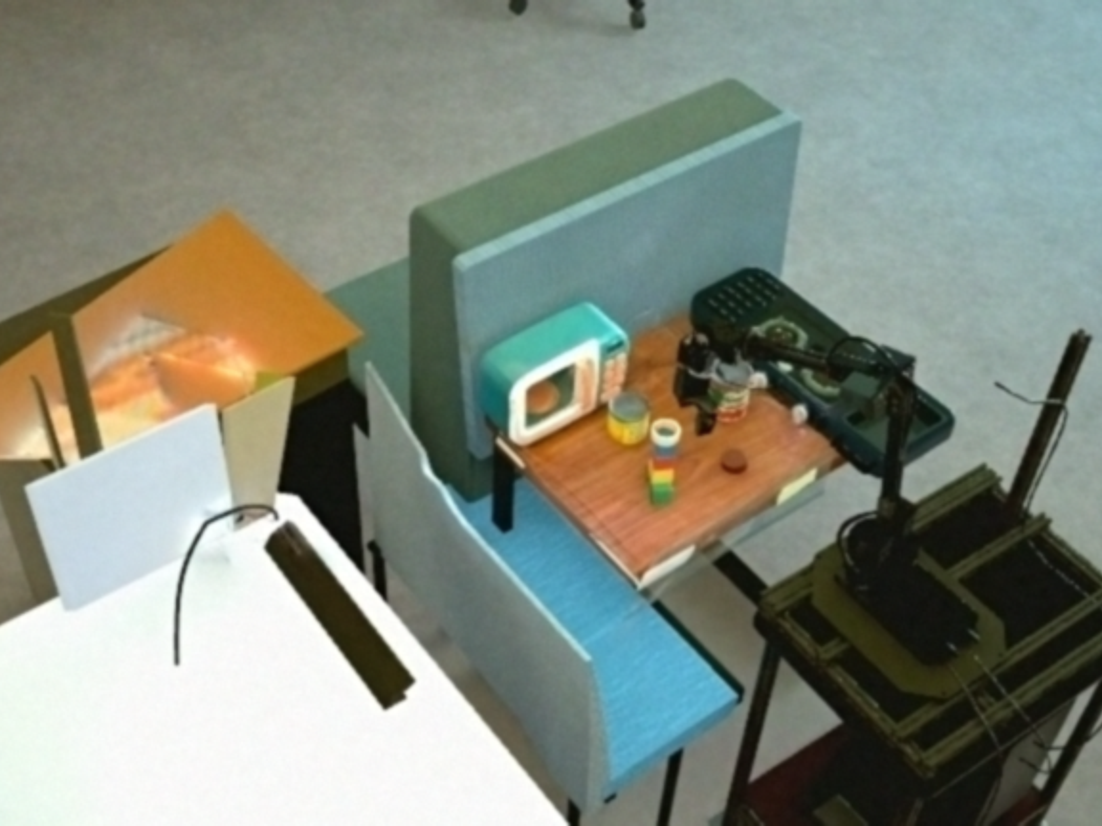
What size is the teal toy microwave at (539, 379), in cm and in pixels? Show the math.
True size: about 25.1 cm
Opposite edges: (482, 410), (625, 335)
Size in pixels = sqrt((625 - 482)^2 + (410 - 335)^2) = 161 px
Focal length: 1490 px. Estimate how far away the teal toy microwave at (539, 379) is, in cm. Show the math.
Depth = focal length * true size / size in pixels = 1490 * 25.1 / 161 = 232.3 cm
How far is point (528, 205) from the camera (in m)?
2.270
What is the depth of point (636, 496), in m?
2.266
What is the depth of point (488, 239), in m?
2.211
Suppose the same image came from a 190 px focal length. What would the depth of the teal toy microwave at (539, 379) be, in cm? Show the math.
Depth = focal length * true size / size in pixels = 190 * 25.1 / 161 = 29.6 cm
